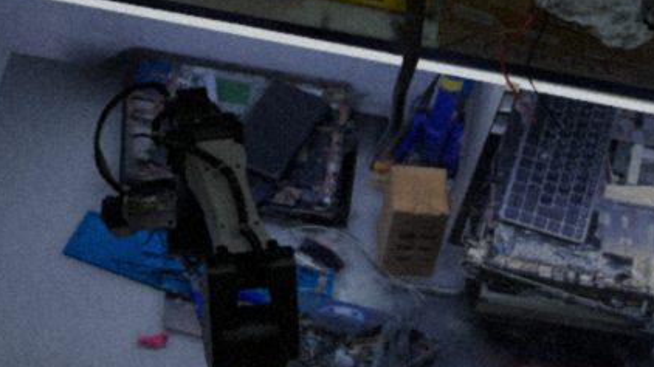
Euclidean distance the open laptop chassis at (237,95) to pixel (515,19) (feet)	2.0
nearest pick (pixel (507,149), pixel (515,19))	pixel (515,19)
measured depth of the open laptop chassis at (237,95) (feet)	7.4
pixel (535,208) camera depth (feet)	6.7
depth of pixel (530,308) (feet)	6.7
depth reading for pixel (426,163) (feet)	7.2
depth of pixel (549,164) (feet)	6.8
